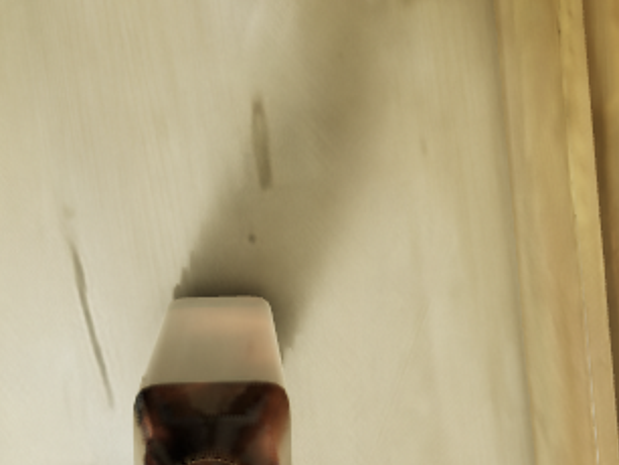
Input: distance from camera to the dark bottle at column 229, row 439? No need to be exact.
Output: It's about 17 centimeters away.
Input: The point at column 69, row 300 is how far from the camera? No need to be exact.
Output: Around 27 centimeters.
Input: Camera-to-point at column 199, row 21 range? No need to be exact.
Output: It's roughly 25 centimeters from the lens.
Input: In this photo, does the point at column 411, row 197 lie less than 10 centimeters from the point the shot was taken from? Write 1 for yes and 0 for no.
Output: 0
